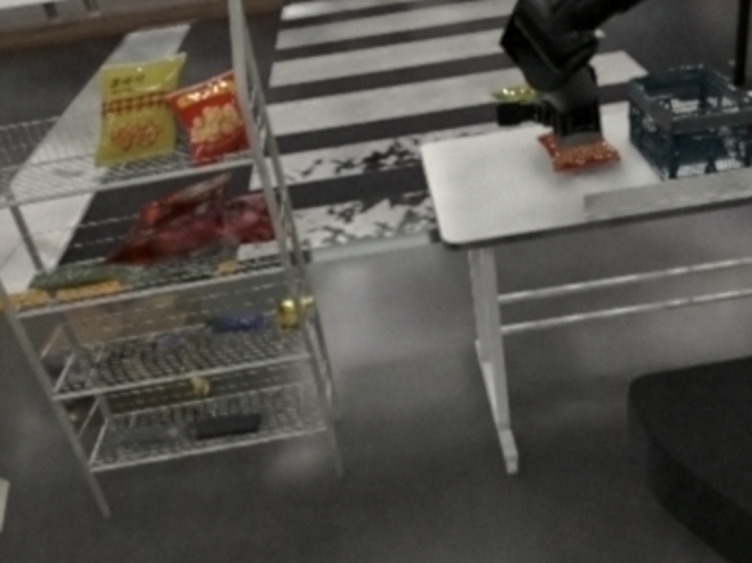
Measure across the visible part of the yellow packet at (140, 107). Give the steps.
True size ≈ 22.4 cm
Opposite edges: (137, 160), (143, 62)
Size in the image = √((143 − 137)² + (160 − 62)²) = 98 px
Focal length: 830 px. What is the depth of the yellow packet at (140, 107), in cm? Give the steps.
Depth = focal length × true size ÷ size in the image = 830 × 22.4 ÷ 98 = 189.7 cm
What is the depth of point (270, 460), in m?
2.423
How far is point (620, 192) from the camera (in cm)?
180.2
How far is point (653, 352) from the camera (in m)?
2.627
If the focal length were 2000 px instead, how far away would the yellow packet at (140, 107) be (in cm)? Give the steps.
Depth = focal length × true size ÷ size in the image = 2000 × 22.4 ÷ 98 = 457.1 cm
